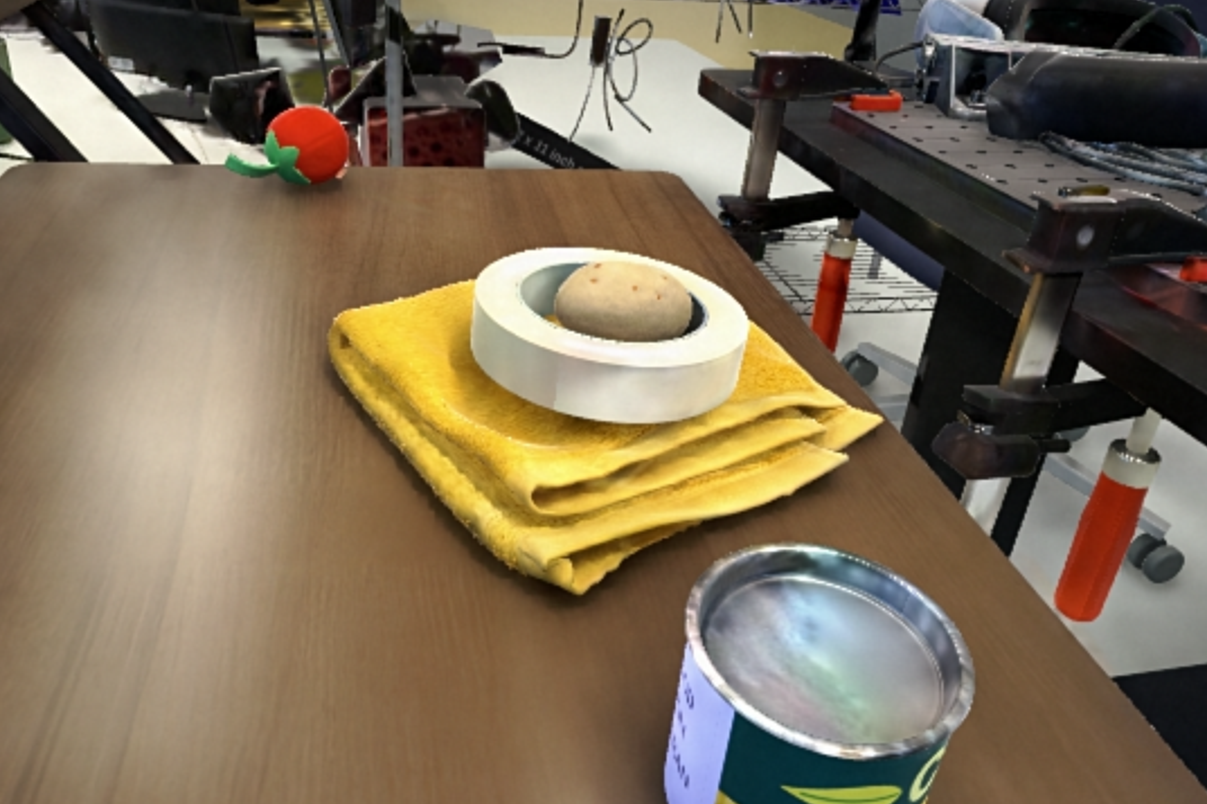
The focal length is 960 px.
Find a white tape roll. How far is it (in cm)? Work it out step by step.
Pixel: (555, 363)
Endpoints: (473, 309), (740, 362)
Apparent size = sqrt((740 - 473)**2 + (362 - 309)**2) = 272 px
Physical size ~ 10.5 cm
Depth = focal length * physical size / apparent size = 960 * 10.5 / 272 = 37.1 cm
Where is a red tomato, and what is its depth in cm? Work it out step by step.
Pixel: (316, 131)
Endpoints: (285, 110), (285, 181)
Apparent size = 181 - 110 = 71 px
Physical size ~ 4.5 cm
Depth = focal length * physical size / apparent size = 960 * 4.5 / 71 = 60.8 cm
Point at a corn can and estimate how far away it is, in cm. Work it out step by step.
Pixel: (818, 645)
Endpoints: (677, 700), (949, 735)
Apparent size = sqrt((949 - 677)**2 + (735 - 700)**2) = 274 px
Physical size ~ 6.1 cm
Depth = focal length * physical size / apparent size = 960 * 6.1 / 274 = 21.4 cm
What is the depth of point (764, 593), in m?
0.24
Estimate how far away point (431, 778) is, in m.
0.24
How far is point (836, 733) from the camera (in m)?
0.21
